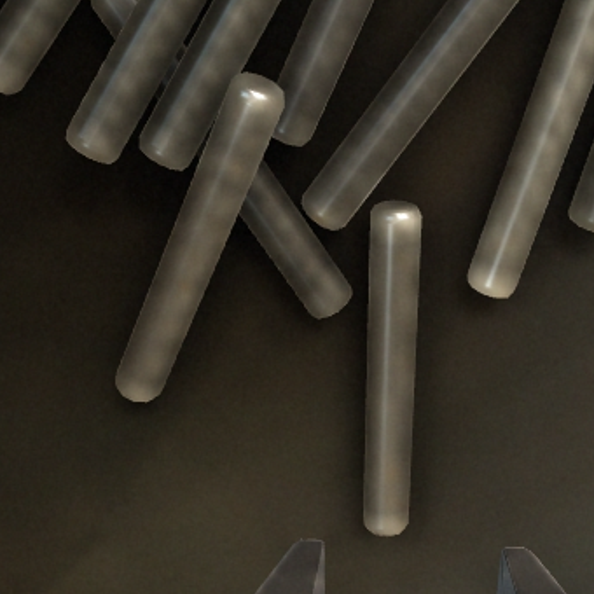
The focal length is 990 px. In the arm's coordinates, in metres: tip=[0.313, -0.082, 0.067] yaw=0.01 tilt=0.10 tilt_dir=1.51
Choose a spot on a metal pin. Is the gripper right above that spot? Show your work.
Metal pin: at (399, 306)
Spot straight below the gripper: (408, 419)
Error right in the picture ≈ -0.002 m
Error up in the picture ≈ 0.019 m
Picture right, in the arm's axes = (cos(yaw), sin(yaw)) = (cos(0.01), sin(0.01)) = (1.000, 0.010)
Picture up, in the arm's axes = (-sin(yaw), cos(yaw)) = (-0.010, 1.000)
Move = error right × picture right + error up × picture up = -0.002 × (1.000, 0.010) + 0.019 × (-0.010, 1.000) = (-0.002, 0.019) m
New position = tip + move = (0.313, -0.082) + (-0.002, 0.019) = (0.311, -0.063) m
Length of the move = √((-0.002)² + 0.019²) = 0.019 m
Lined up (within 0.02 m)? 0.019 < 0.02, so yes
